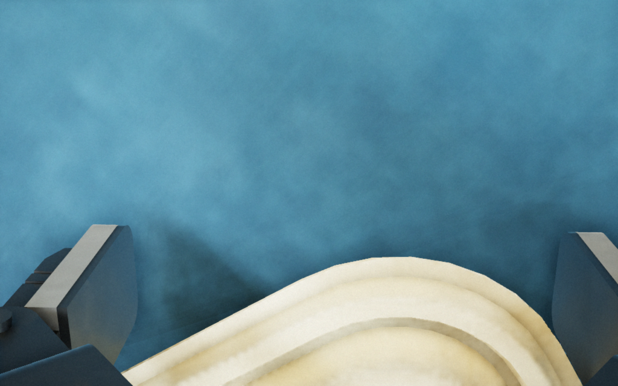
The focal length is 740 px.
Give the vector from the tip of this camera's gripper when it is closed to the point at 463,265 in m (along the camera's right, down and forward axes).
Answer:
(0.028, 0.003, 0.013)

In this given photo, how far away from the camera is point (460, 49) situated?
0.499 feet

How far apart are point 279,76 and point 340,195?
2.9 cm

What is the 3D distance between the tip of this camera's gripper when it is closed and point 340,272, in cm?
3.3

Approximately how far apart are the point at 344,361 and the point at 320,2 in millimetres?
73

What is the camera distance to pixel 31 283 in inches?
5.06

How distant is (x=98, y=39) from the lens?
154 millimetres

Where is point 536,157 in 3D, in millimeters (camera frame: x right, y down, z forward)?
(49, -8, 159)

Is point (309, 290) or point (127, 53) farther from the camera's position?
point (127, 53)

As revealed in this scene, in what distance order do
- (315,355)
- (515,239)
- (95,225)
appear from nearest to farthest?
(315,355), (95,225), (515,239)

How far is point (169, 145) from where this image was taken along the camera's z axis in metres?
0.16

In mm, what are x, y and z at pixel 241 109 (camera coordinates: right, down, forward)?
(-15, -18, 158)

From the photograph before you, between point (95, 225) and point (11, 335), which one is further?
point (95, 225)

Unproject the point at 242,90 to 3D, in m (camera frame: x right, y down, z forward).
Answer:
(-0.014, -0.022, 0.157)

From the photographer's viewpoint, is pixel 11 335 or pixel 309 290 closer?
pixel 11 335

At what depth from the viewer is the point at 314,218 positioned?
16.6 centimetres

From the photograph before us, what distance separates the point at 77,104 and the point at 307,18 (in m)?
0.05

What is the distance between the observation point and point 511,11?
0.15 meters

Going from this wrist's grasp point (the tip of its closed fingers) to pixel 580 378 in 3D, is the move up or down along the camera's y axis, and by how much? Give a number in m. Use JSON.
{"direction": "down", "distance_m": 0.019}

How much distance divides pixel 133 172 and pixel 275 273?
0.130ft

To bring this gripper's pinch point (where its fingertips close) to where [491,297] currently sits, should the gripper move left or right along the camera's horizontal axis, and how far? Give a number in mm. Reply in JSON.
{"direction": "right", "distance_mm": 23}

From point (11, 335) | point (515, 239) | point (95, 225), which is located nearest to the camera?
point (11, 335)

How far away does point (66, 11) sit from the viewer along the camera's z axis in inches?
5.99

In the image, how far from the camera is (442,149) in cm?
16.0

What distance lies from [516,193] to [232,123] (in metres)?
0.06

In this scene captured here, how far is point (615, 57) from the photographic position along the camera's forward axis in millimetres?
152

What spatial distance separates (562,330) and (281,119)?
0.07m
